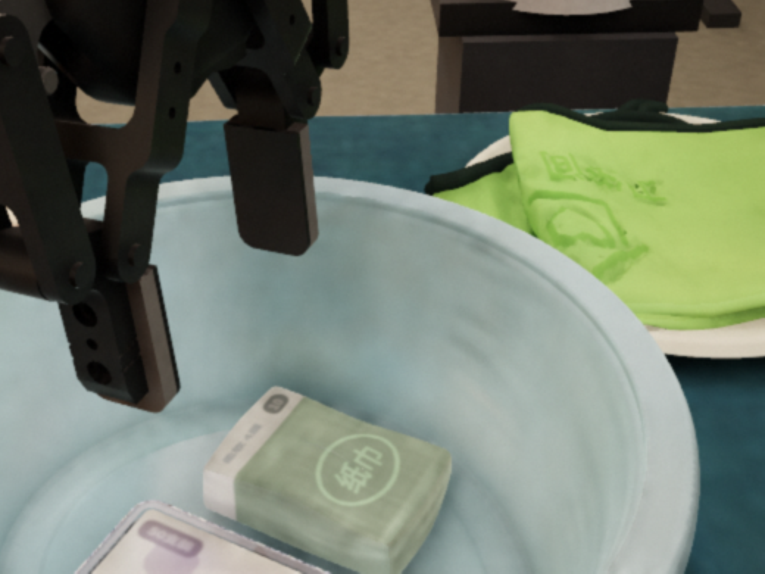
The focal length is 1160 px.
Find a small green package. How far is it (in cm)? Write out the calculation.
Location: (297, 456)
Opposite edges: (221, 443), (433, 522)
Size in the image = √((433 − 221)² + (522 − 443)²) = 226 px
Real size ≈ 8.1 cm
Distance = focal length × real size ÷ size in the image = 1160 × 8.1 ÷ 226 = 41.6 cm
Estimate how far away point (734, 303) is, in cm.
49.1
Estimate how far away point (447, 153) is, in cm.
63.9
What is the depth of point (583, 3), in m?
0.744
